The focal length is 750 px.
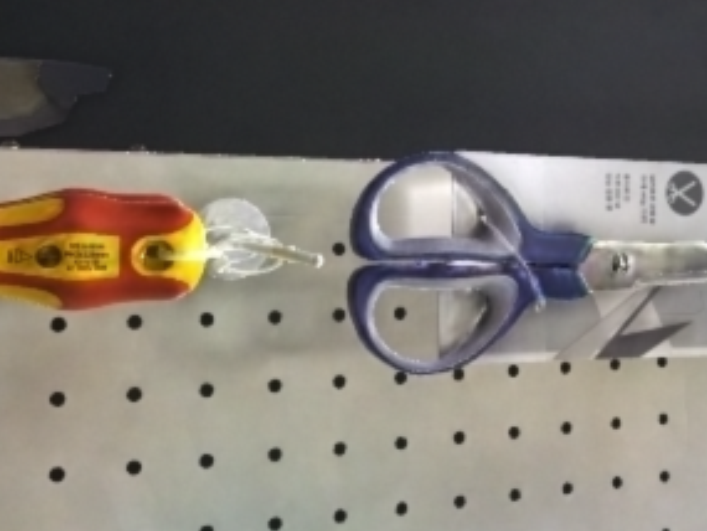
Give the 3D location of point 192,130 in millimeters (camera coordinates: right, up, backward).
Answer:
(-79, 66, -362)

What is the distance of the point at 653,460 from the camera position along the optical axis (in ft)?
1.282

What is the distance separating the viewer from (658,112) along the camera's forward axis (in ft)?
1.481

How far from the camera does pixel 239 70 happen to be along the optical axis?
0.367 m

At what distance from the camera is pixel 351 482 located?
33.5 centimetres

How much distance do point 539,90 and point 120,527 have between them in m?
0.309

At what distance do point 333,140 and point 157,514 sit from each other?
0.196m

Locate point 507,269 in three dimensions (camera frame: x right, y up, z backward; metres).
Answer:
(0.051, -0.001, -0.254)

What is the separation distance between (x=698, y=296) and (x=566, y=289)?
0.063 metres

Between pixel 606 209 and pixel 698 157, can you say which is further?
pixel 698 157

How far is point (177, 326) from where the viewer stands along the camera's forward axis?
0.309 m

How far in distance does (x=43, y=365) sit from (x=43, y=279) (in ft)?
0.349

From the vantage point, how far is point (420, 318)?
1.133 feet

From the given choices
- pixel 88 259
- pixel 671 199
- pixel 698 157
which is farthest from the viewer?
pixel 698 157

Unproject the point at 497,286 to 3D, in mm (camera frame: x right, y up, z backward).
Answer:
(48, -7, -255)

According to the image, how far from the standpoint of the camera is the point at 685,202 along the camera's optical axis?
0.936ft

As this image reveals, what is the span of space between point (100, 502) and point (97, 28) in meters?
0.211

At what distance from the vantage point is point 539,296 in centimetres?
26.0

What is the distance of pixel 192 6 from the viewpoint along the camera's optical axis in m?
0.357

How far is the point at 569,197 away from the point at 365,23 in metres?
0.171

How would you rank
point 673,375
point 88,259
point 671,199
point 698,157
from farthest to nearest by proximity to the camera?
point 698,157, point 673,375, point 671,199, point 88,259

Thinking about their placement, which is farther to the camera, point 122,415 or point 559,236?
point 122,415

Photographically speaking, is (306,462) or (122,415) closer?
(122,415)
